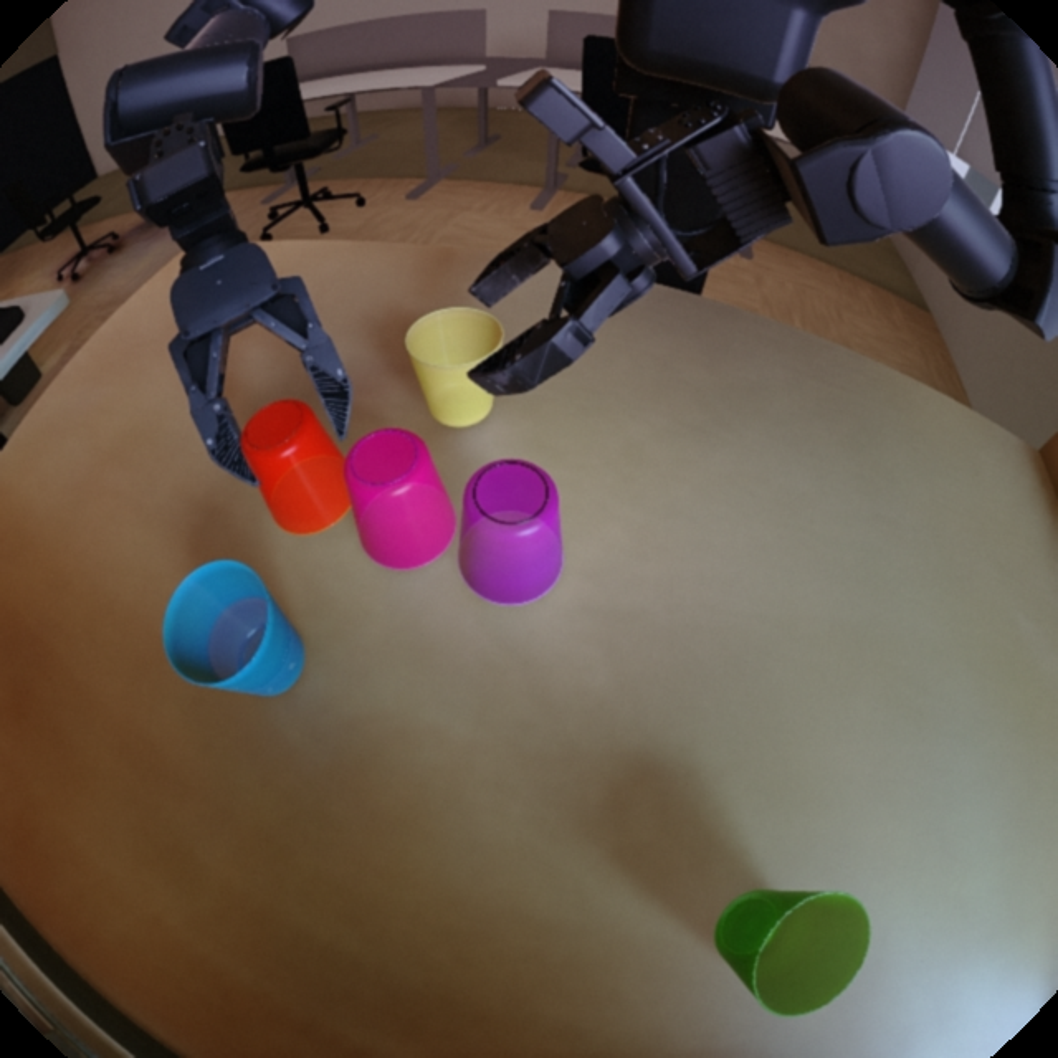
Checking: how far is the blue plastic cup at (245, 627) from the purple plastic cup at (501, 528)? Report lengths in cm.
18.5
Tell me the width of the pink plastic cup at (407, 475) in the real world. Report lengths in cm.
6.4
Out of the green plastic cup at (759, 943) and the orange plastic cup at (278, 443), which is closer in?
green plastic cup
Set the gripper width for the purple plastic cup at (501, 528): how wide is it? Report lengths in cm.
6.3
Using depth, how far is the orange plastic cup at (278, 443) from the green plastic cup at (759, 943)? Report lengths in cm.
40.5
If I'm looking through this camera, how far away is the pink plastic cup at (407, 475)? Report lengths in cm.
28.8
